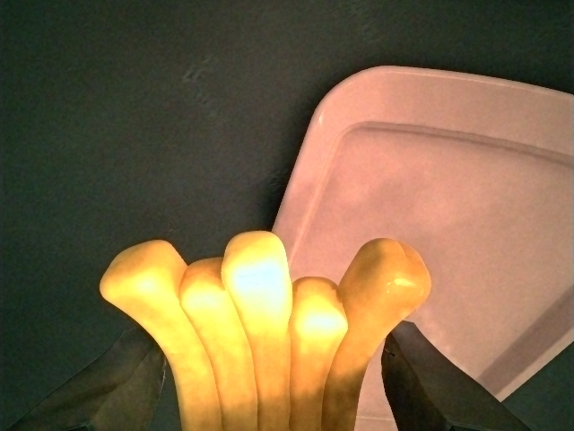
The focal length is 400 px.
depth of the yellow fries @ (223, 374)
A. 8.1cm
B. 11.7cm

A

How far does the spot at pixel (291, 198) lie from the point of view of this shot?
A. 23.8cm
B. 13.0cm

B

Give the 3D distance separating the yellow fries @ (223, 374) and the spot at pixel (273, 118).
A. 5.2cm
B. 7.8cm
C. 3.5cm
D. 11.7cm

B

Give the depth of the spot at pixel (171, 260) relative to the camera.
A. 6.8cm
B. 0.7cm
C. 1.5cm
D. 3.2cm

A

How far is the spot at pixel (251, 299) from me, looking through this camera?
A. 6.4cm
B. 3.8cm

A

